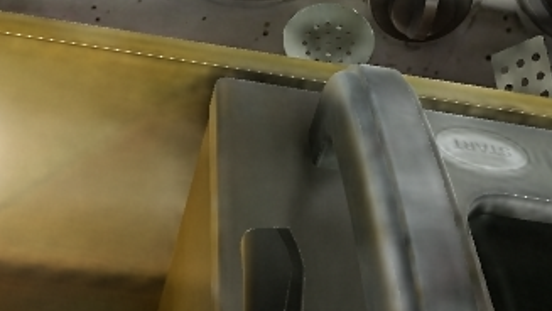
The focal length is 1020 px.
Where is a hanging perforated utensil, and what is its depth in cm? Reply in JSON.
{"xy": [530, 68], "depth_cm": 47.6}
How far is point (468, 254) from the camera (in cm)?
18.0
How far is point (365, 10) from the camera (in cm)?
54.6
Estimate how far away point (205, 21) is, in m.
0.545
